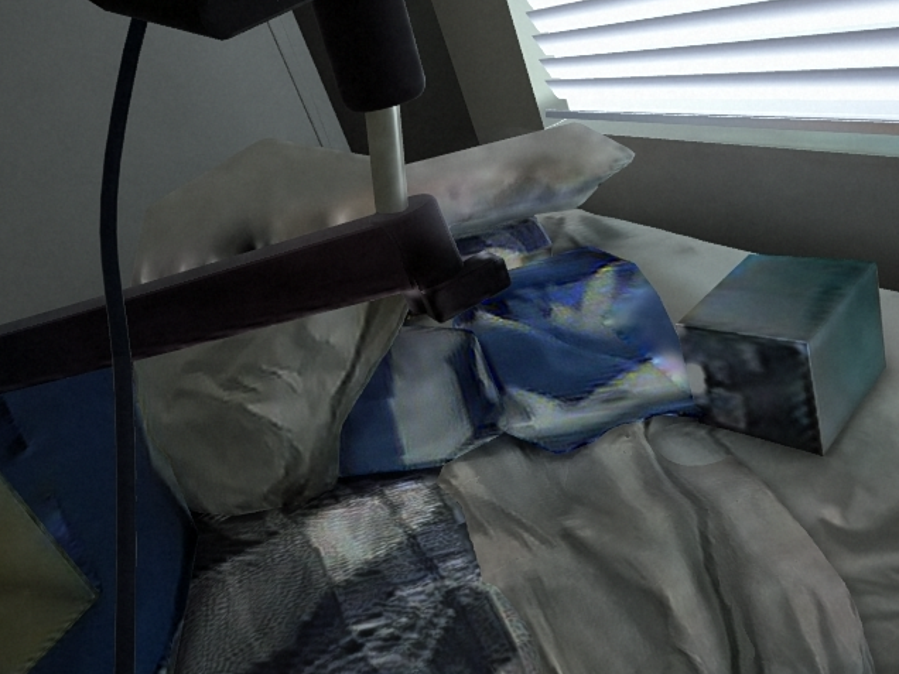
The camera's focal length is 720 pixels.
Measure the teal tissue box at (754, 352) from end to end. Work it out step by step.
True span: about 18.0 cm
Endpoints: (681, 349), (886, 360)
Span in the image = sqrt((886 - 681)^2 + (360 - 349)^2) = 205 px
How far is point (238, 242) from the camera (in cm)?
73.4
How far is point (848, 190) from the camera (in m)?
0.916
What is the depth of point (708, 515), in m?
0.531
